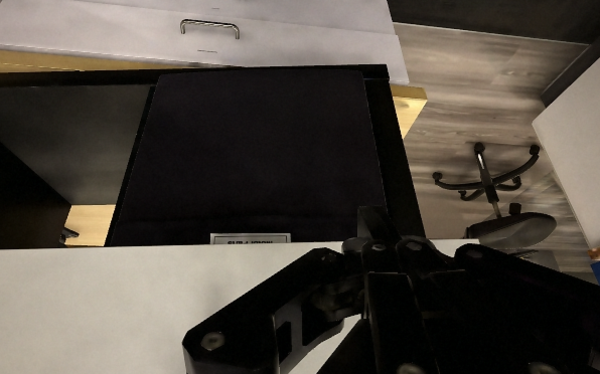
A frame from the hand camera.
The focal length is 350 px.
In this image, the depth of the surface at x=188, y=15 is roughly 68.6 cm.
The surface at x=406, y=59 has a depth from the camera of 163.9 cm.
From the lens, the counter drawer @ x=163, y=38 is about 64.3 cm away.
